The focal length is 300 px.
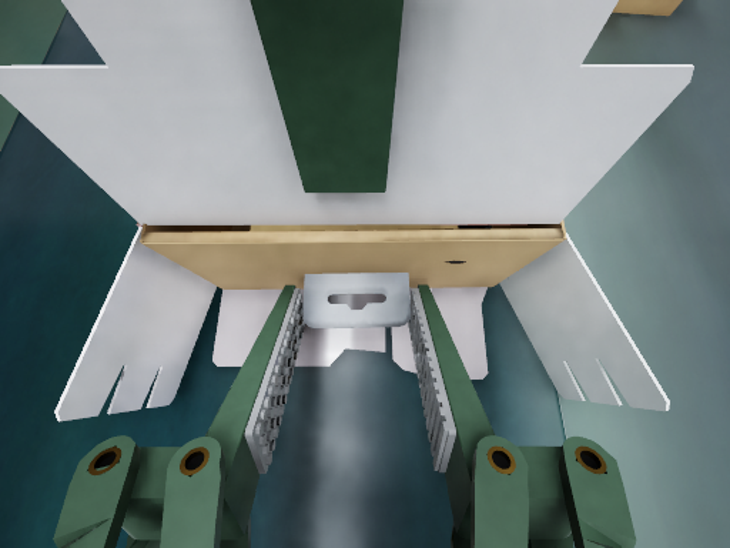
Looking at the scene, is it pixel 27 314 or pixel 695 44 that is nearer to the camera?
pixel 27 314

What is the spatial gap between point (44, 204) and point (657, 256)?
1.287 feet

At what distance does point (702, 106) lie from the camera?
0.224m

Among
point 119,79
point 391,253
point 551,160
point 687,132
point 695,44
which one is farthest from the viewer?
point 695,44

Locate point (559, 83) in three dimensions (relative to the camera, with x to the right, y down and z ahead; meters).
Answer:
(0.044, -0.043, 0.067)

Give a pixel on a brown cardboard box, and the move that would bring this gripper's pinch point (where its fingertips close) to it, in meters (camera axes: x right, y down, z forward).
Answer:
[314,253], offset (-0.016, -0.023, -0.022)

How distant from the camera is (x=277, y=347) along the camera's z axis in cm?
10.4

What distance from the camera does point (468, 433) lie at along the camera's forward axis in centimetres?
7.7

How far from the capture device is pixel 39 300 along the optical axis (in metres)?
0.175

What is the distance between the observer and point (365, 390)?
159 mm

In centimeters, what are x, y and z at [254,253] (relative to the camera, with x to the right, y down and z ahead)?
(-4.4, -0.8, 11.9)

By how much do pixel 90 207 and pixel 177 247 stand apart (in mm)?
139

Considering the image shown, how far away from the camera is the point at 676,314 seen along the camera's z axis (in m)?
0.175

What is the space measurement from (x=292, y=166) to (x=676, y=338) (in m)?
0.226

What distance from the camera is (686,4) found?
10.20 inches

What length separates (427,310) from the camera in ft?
0.391

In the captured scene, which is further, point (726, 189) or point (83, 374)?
point (726, 189)
